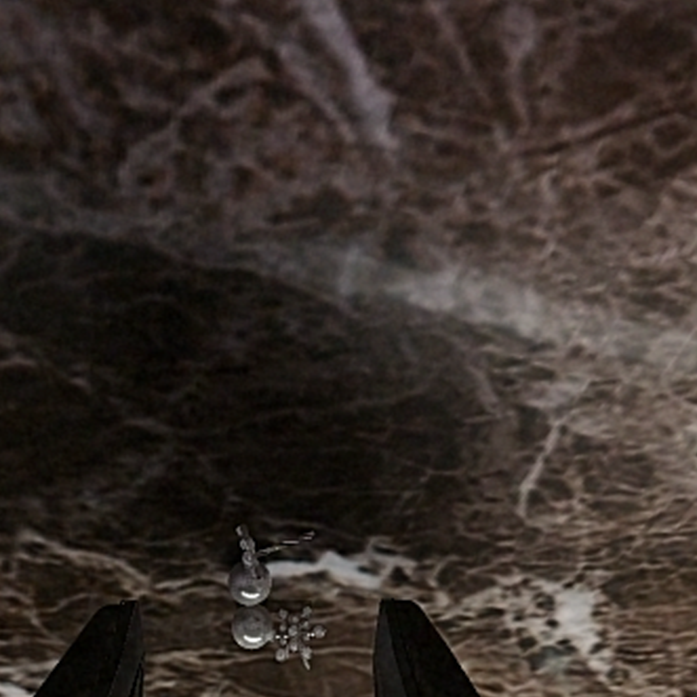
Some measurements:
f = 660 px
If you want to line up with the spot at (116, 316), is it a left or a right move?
Hmm, left.
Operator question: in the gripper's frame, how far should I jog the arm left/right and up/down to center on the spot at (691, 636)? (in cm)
It's 8 centimeters right and 2 centimeters down.
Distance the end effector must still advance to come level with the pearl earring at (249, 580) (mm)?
Close to 10 millimeters.
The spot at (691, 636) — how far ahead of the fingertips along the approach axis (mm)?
The spot at (691, 636): 15 millimeters.
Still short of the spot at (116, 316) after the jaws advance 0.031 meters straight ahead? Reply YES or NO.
NO.
